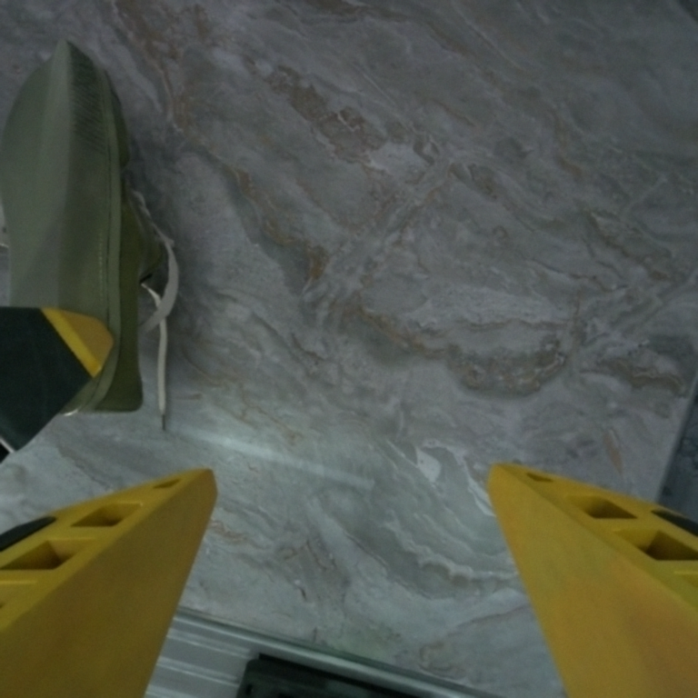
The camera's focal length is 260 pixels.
[INFO] distant one of the lace at 171,294, point 573,422: Point 573,422
[INFO] range point 557,532 to the lace at 171,294: 24.2 cm
[INFO] range point 190,137 to point 652,88: 43.8 cm
[INFO] range to point 557,532: 6.2 cm
